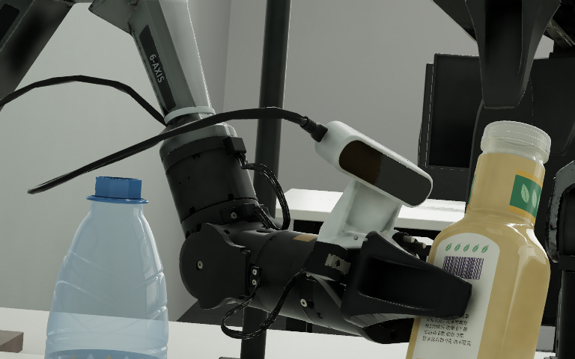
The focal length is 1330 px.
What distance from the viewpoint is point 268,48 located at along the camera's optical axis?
121.7cm

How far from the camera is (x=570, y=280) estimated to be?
43.36 inches

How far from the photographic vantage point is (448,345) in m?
0.743

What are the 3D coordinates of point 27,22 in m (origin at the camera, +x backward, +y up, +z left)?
(-1.048, 0.124, 0.205)

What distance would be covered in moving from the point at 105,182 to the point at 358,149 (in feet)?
0.571

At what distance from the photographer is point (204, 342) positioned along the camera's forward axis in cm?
142.5

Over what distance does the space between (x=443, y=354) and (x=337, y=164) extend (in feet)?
0.438

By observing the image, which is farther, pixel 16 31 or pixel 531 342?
pixel 16 31

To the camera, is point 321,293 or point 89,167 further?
point 321,293

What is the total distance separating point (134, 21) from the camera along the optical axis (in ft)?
3.168

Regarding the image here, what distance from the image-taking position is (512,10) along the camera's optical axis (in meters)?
0.793

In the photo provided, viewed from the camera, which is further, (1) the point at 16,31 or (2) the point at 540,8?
(1) the point at 16,31

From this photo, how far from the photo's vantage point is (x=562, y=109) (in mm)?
834

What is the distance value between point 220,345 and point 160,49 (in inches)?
21.03

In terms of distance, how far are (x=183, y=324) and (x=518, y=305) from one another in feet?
2.755

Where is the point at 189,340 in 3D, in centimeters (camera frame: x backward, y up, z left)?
(-143.2, -17.4, 10.6)

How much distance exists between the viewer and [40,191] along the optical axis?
0.785 metres
